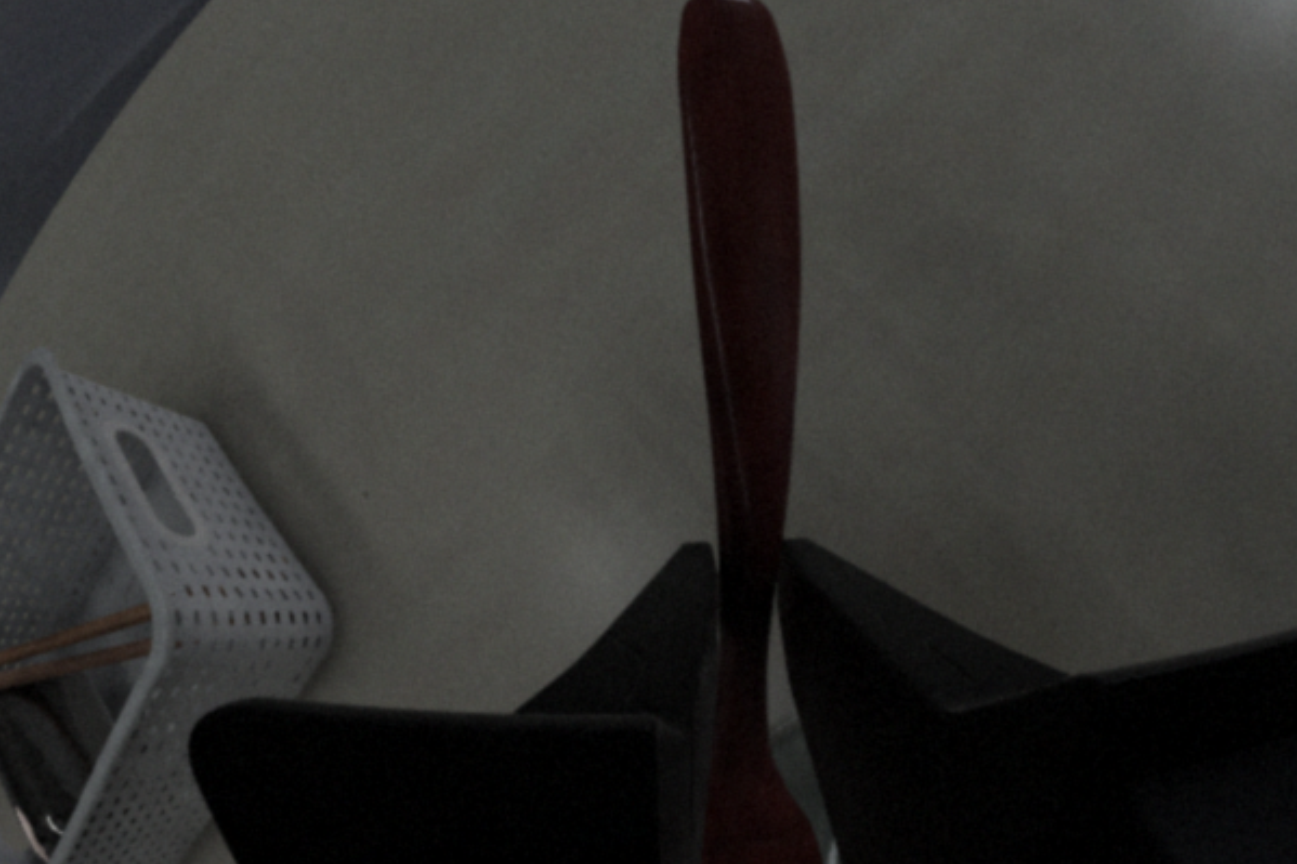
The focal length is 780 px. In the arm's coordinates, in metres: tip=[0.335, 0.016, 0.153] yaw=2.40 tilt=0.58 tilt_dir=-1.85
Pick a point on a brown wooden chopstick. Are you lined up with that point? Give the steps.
Brown wooden chopstick: pixel (20, 674)
Where the gripper would land: (813, 568)
Gap right in the picture ≈ -0.310 m
Gap up in the picture ≈ -0.054 m
Picture right, in the arm's axes = (cos(yaw), sin(yaw)) = (cos(2.40), sin(2.40)) = (-0.737, 0.675)
Picture up, in the arm's axes = (-sin(yaw), cos(yaw)) = (-0.675, -0.737)
Move = gap right · picture right + gap up · picture up = -0.310 · (-0.737, 0.675) + (-0.054) · (-0.675, -0.737) = (0.265, -0.169) m
Target = tip + move = (0.335, 0.016) + (0.265, -0.169) = (0.600, -0.153) m
Length of the move = √(0.265² + (-0.169)²) = 0.314 m
Lined up (within 0.02 m)? 0.314 ≥ 0.02, so no
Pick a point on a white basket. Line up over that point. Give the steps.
White basket: pixel (200, 533)
Where the gripper would land: (813, 568)
Gap right in the picture ≈ -0.191 m
Gap up in the picture ≈ 0.011 m
Picture right, in the arm's axes = (cos(yaw), sin(yaw)) = (cos(2.40), sin(2.40)) = (-0.737, 0.675)
Picture up, in the arm's axes = (-sin(yaw), cos(yaw)) = (-0.675, -0.737)
Move = gap right · picture right + gap up · picture up = -0.191 · (-0.737, 0.675) + 0.011 · (-0.675, -0.737) = (0.133, -0.137) m
Target = tip + move = (0.335, 0.016) + (0.133, -0.137) = (0.468, -0.121) m
Length of the move = √(0.133² + (-0.137)²) = 0.191 m
Already lined up (within 0.02 m)? 0.191 ≥ 0.02, so no
